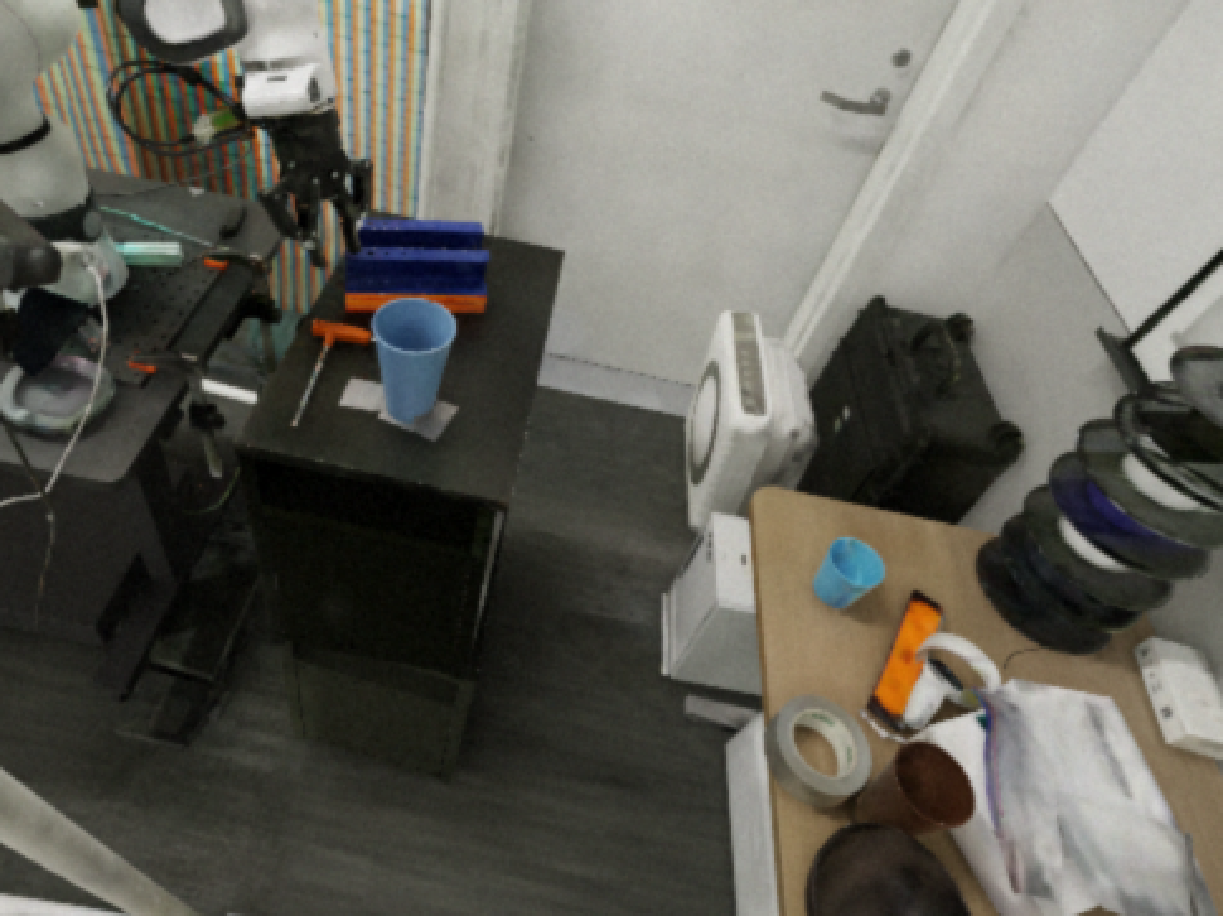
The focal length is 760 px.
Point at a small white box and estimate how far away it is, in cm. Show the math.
Pixel: (1181, 677)
Opposite edges: (1155, 711), (1217, 685)
Size in pixels = sqrt((1217 - 1155)^2 + (711 - 685)^2) = 67 px
Real size: about 9.5 cm
Depth = focal length * real size / size in pixels = 760 * 9.5 / 67 = 107.8 cm
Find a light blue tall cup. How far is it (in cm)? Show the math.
Pixel: (424, 326)
Opposite edges: (388, 411), (423, 298)
Size in pixels = sqrt((423 - 388)^2 + (411 - 298)^2) = 118 px
Real size: about 13.9 cm
Depth = focal length * real size / size in pixels = 760 * 13.9 / 118 = 89.5 cm
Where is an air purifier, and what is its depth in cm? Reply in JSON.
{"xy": [752, 447], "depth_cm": 174.5}
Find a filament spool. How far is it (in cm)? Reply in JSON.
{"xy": [1146, 493], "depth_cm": 96.2}
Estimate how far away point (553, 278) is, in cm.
114.6
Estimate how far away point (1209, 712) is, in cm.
101.9
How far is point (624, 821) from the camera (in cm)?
152.3
